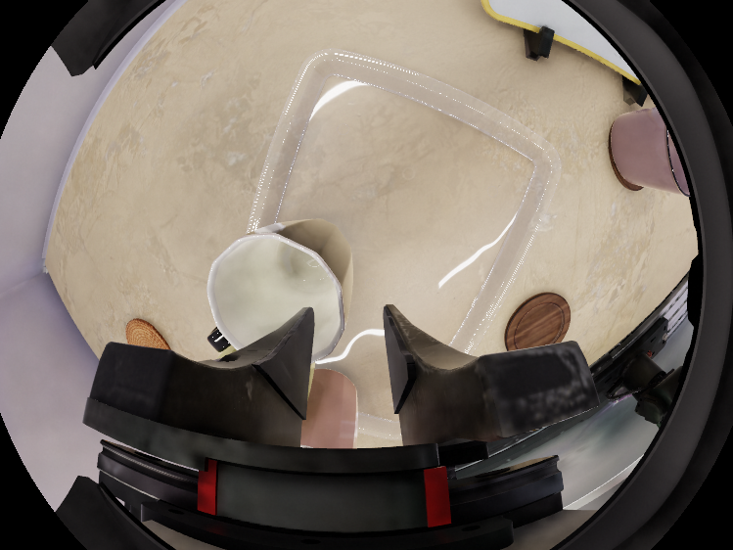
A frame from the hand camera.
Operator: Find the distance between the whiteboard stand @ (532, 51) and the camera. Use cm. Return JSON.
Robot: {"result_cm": 15.6}
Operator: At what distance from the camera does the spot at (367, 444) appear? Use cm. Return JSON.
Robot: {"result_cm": 34.4}
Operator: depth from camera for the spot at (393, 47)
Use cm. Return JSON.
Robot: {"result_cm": 18.1}
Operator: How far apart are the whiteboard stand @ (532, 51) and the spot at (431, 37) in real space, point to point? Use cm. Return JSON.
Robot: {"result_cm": 9.8}
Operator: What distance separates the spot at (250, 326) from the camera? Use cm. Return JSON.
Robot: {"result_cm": 17.2}
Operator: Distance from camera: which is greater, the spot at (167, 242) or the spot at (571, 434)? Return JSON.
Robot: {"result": "spot at (571, 434)"}
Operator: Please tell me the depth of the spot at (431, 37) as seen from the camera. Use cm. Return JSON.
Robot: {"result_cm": 17.5}
